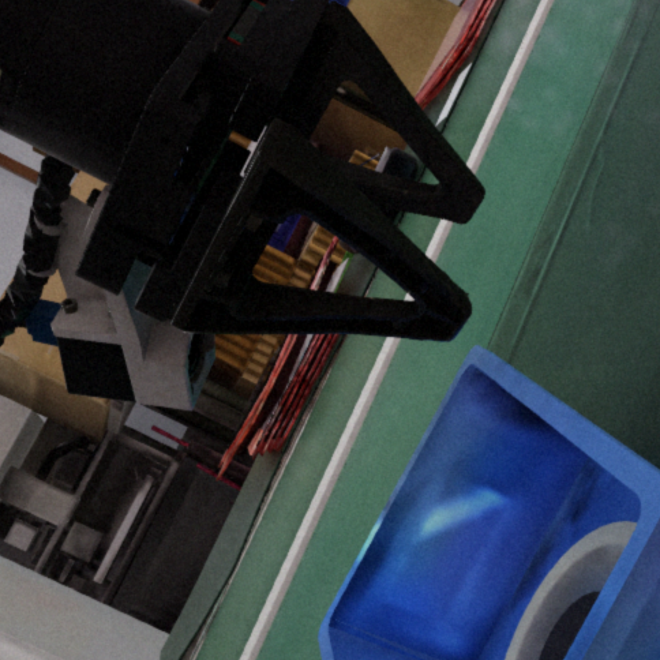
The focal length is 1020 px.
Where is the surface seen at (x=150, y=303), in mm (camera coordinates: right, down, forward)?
(-47, -7, 271)

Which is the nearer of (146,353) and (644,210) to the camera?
(146,353)

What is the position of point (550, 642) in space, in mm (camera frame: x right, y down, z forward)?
(62, 88, 291)

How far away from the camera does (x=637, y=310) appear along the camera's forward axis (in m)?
0.392

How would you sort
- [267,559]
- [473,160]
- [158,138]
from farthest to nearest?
[267,559]
[473,160]
[158,138]

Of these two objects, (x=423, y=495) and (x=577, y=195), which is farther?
(x=577, y=195)

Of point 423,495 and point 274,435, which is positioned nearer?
point 423,495

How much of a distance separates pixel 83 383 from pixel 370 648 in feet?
0.449

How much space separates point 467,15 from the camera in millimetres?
1395

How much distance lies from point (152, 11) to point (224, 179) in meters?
0.050

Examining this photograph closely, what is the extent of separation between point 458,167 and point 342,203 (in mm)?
79

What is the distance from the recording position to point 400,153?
1.271m

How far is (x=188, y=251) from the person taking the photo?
25.8 cm

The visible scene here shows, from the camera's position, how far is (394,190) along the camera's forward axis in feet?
1.078

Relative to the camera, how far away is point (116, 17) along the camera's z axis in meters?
0.261

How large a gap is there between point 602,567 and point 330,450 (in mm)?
621

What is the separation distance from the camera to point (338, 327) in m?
0.282

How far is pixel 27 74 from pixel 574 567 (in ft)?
0.679

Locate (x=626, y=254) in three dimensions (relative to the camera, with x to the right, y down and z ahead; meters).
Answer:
(0.126, -0.032, 0.427)

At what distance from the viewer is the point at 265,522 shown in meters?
1.105

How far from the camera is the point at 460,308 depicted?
27.5cm

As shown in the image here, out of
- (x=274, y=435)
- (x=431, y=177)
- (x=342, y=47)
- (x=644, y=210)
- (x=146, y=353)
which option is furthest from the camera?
(x=274, y=435)

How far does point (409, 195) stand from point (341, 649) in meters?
0.157
